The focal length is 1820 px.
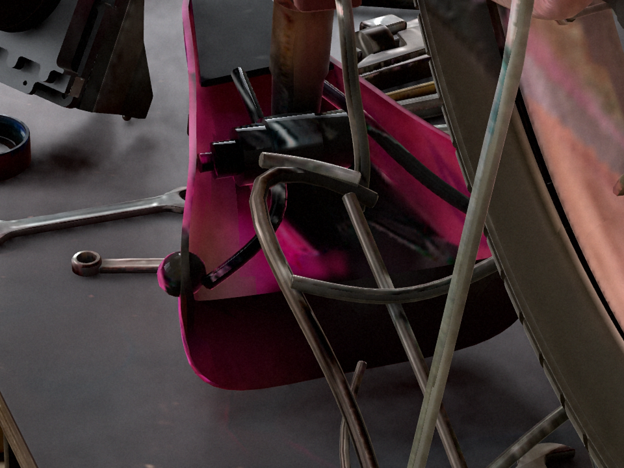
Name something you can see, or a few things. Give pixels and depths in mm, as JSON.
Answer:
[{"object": "open end wrench", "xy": [116, 212], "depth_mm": 820}, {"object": "ring wrench", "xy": [90, 262], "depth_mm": 780}, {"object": "upturned pink bicycle", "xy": [598, 269], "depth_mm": 481}]

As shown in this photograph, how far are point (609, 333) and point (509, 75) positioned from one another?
113mm

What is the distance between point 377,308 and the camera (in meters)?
0.694

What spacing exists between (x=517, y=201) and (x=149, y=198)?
0.359 m

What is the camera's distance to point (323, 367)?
1.790 feet

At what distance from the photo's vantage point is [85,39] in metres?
0.810

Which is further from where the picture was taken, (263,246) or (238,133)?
(238,133)

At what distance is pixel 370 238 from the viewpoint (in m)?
0.572

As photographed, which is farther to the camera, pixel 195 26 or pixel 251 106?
pixel 195 26

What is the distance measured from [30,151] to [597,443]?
44.9 cm

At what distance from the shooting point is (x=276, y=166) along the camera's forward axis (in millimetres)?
577

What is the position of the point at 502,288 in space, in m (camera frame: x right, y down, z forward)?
(0.074, 0.021, 0.706)

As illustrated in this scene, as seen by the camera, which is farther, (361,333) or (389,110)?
(389,110)

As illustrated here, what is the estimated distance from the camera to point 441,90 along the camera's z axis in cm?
51.9

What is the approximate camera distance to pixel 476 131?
507 millimetres

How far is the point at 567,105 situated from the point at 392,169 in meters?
0.267

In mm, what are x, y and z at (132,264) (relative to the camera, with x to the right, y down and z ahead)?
(-77, 13, 785)

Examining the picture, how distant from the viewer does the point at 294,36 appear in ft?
2.271
